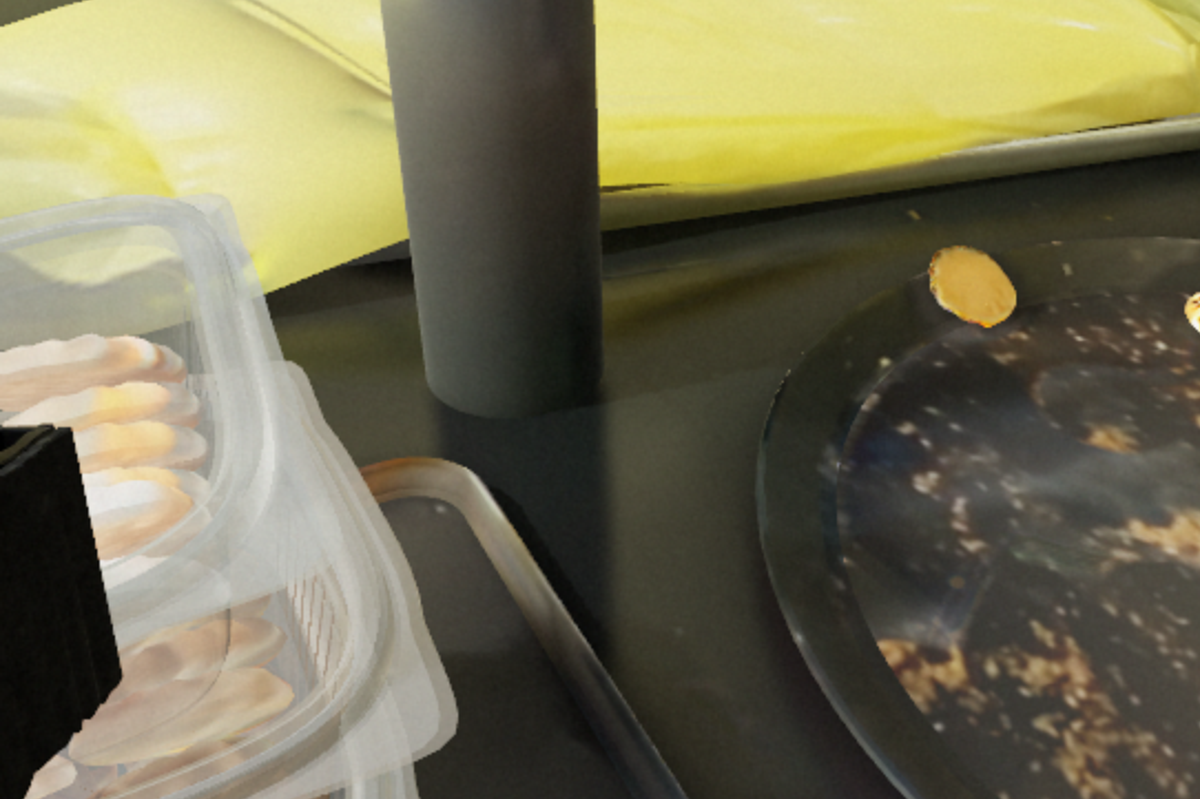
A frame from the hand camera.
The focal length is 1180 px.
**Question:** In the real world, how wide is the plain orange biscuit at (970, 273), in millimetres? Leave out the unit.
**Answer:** 41

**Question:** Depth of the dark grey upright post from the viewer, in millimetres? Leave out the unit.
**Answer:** 381

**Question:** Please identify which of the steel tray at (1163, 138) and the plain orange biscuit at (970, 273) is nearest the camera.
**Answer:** plain orange biscuit

